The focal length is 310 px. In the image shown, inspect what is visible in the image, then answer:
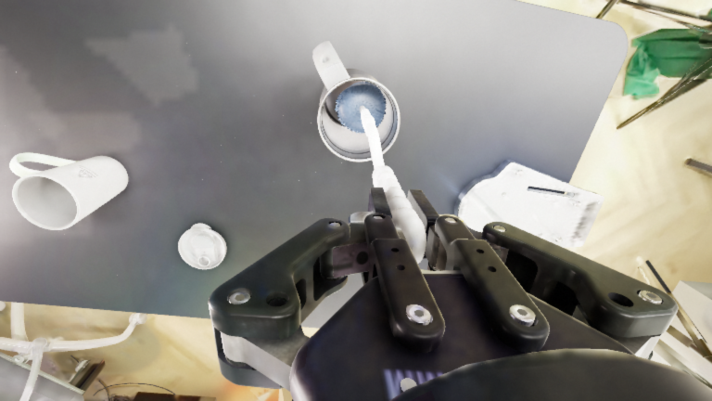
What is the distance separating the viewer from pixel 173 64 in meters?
0.491

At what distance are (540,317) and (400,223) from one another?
68 millimetres

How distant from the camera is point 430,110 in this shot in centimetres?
54.1

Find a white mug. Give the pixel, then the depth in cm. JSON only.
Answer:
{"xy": [47, 196], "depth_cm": 47.8}

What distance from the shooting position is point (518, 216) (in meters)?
0.607

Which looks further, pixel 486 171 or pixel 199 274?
pixel 199 274

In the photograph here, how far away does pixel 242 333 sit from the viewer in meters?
0.080

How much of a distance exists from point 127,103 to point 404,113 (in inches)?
17.90

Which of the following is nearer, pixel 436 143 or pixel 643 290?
pixel 643 290

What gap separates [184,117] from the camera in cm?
52.3

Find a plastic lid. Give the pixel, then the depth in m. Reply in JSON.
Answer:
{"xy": [195, 242], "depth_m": 0.602}

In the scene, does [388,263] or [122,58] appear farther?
[122,58]

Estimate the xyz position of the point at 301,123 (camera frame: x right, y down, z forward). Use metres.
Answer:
(-0.093, -0.131, 0.537)

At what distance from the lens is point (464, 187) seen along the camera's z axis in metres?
0.600

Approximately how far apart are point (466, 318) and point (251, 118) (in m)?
0.520

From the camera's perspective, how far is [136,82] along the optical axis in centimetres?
49.8

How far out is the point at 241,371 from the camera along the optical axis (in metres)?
0.085

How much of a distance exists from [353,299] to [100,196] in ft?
1.839

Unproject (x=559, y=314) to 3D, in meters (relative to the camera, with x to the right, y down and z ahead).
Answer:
(0.055, 0.031, 0.085)
